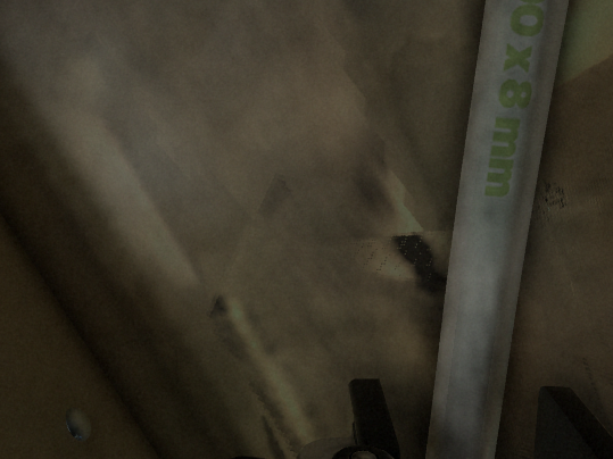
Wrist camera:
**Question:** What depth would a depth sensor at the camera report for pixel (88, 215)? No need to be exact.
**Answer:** 7 in.

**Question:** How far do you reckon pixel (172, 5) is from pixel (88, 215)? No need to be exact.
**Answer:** 2 in.

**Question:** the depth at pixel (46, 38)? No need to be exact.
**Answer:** 6 in.

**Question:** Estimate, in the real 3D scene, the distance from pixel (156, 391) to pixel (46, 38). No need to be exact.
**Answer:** 4 in.

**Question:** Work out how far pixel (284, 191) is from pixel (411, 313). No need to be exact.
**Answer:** 2 in.

